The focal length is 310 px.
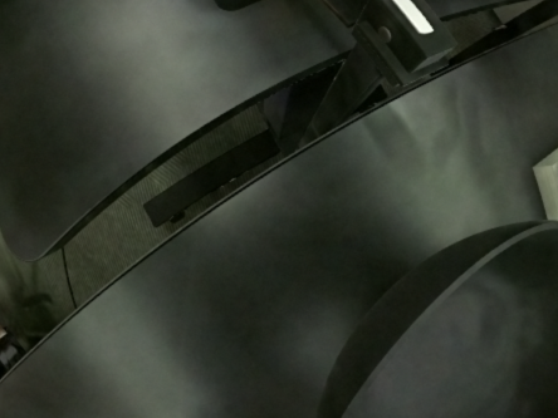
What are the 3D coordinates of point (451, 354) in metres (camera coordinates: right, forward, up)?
(0.089, 0.131, -0.077)

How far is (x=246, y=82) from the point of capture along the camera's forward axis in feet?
0.393

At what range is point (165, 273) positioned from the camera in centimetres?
13.8

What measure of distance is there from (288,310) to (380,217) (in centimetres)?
6.4

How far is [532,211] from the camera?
154 mm

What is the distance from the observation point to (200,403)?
0.459 ft

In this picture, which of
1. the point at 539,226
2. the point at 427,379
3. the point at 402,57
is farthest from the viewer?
the point at 427,379

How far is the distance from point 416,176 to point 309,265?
0.071 m

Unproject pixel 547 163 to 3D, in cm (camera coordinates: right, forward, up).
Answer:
(17.0, 14.3, 3.3)

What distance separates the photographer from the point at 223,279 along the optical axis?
0.141 m

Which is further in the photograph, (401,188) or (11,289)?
(11,289)

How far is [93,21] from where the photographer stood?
0.114 m

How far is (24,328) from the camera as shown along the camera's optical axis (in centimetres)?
80.9

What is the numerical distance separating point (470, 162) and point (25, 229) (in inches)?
9.23

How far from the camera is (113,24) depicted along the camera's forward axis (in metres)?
0.114

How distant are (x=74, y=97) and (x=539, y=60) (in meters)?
0.296

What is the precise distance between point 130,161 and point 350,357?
109mm

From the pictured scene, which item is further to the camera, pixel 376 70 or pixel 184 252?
pixel 184 252

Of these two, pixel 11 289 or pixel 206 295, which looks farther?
pixel 11 289

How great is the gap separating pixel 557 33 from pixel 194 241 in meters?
0.324

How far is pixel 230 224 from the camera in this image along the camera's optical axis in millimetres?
141

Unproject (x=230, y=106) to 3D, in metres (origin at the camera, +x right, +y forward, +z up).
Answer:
(-0.020, 0.119, 0.041)

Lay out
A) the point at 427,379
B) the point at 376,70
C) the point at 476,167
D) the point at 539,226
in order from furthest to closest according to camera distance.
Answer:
1. the point at 476,167
2. the point at 427,379
3. the point at 376,70
4. the point at 539,226
